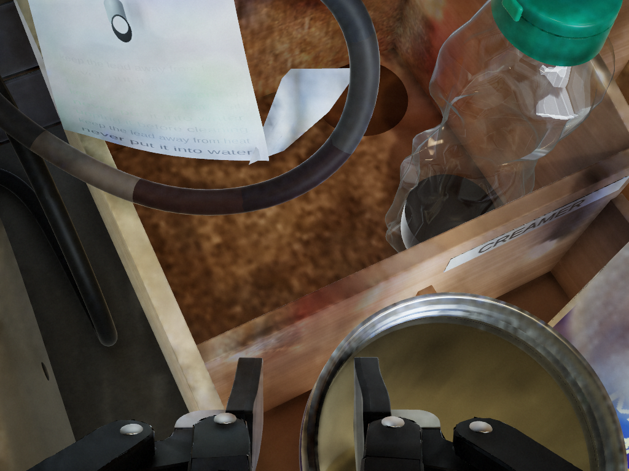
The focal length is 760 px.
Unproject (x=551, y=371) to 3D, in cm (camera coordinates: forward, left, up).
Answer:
(21.7, -6.8, -3.9)

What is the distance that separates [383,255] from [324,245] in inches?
1.23

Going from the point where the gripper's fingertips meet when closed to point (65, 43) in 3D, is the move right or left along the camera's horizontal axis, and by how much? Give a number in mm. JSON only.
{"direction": "left", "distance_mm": 68}

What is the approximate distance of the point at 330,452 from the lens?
11.81 inches

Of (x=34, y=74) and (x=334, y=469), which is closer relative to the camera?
(x=334, y=469)

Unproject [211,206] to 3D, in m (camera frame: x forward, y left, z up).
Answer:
(0.233, 0.032, 0.009)

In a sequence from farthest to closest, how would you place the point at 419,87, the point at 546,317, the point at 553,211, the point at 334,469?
the point at 419,87
the point at 546,317
the point at 334,469
the point at 553,211

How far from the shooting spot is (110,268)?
0.388 m

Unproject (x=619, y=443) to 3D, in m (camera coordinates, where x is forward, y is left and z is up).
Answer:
(0.193, -0.078, -0.053)

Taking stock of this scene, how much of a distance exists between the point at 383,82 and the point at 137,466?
0.326 metres

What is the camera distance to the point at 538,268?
374mm

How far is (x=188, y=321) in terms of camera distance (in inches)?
14.48

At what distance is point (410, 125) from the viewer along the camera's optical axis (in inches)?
16.91

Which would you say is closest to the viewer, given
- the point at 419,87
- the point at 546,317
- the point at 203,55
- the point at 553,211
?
the point at 203,55

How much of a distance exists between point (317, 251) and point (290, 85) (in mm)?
163

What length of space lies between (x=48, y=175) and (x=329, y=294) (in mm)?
119

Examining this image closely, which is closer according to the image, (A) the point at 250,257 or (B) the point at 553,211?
(B) the point at 553,211

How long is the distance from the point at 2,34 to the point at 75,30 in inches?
6.66

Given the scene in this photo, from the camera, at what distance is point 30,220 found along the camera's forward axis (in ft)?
1.302

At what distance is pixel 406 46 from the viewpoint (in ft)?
1.443

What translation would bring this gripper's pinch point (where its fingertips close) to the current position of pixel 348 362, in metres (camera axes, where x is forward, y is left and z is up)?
(0.002, -0.011, 0.007)

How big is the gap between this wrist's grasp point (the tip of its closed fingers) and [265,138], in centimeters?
7.4

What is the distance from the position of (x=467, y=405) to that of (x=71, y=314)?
0.676 ft

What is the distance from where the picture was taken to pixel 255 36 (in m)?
0.384

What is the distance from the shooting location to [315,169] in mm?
226

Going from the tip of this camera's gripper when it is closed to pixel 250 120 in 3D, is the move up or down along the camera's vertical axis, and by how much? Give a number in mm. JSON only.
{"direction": "up", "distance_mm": 76}
